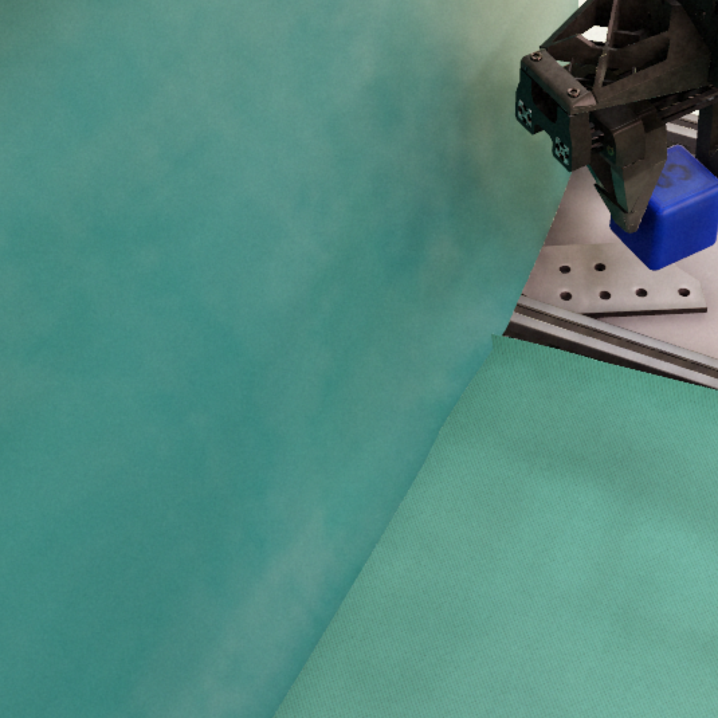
depth check: the surface at (499, 297) beyond the surface at (27, 150)? Reply YES or NO.
YES.
depth check: the surface at (498, 34) beyond the surface at (238, 104)? Reply YES or NO.
YES.
Checking: how far is the surface at (422, 242) from my camera right now, in inches?
About 30 inches from the camera.
Check whether the distance from the camera to the surface at (609, 105) exceeds 20 inches. Reply YES or NO.
YES.
How far does the surface at (389, 61) lie from the point of view of this shot, in inches?
I'd estimate 26 inches.
In three-dimensional space, how far apart are the surface at (27, 150) and the surface at (238, 104), in inches?
Somewhere around 5 inches.
